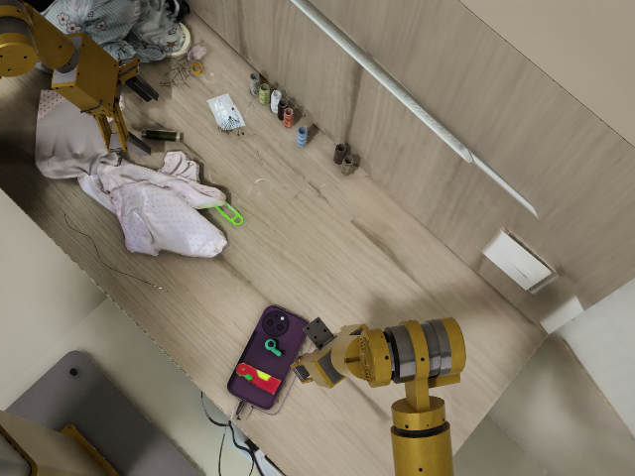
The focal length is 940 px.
Given the pale dotted garment at (x=167, y=190) and the point at (x=196, y=475), the farther one from the lens is the point at (x=196, y=475).
Out of the point at (x=101, y=398) and the dark green cylinder at (x=162, y=136), closest to the camera is the dark green cylinder at (x=162, y=136).
The depth of the purple phone at (x=278, y=323) is 1.46 m.
The real-world distance between the point at (x=29, y=275) and the purple phone at (x=278, y=323) is approximately 1.01 m.
As for the point at (x=29, y=275) and the white packet at (x=220, y=114), the farther away is the point at (x=29, y=275).
